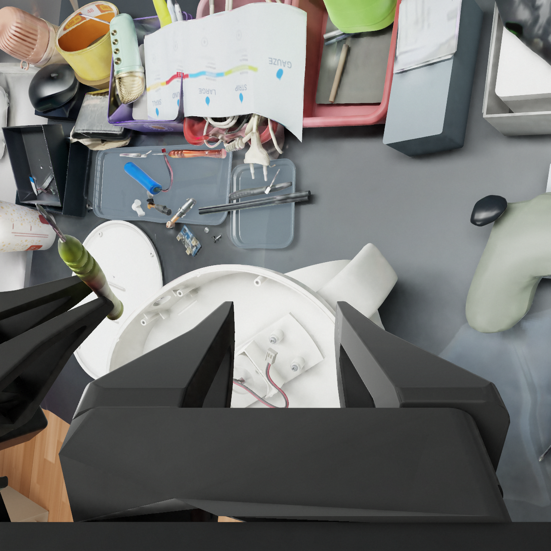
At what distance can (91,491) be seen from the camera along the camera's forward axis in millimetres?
97

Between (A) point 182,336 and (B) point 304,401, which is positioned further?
(B) point 304,401

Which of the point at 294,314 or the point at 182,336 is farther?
the point at 294,314

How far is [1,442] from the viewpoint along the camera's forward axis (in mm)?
328

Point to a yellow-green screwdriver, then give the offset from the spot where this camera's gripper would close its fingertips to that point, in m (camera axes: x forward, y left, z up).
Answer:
(69, 245), offset (0.035, 0.079, 0.024)

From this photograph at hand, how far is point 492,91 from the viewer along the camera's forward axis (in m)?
0.48

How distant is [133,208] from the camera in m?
0.79

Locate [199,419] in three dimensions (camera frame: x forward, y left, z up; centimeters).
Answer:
(10.0, 1.3, -2.5)

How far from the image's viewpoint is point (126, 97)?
752mm

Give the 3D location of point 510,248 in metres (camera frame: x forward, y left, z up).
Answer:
(0.457, -0.183, 0.021)

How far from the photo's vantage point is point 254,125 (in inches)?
24.17

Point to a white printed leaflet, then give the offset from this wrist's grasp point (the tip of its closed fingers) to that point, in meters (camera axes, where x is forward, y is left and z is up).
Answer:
(220, 60), offset (0.450, 0.062, 0.245)

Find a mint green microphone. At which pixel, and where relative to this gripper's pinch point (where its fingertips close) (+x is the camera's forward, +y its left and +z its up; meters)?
(123, 54), offset (0.545, 0.192, 0.287)

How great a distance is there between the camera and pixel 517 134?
1.694 feet

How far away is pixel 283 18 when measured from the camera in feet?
1.90

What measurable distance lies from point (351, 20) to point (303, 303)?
0.31 meters

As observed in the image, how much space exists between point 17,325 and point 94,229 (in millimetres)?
578

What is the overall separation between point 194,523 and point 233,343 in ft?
0.32

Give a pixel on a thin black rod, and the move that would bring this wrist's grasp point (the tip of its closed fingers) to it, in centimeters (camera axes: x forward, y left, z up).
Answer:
[301,196], offset (44.8, -2.6, 9.8)

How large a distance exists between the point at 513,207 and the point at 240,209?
1.029 feet

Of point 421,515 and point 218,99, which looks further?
point 218,99
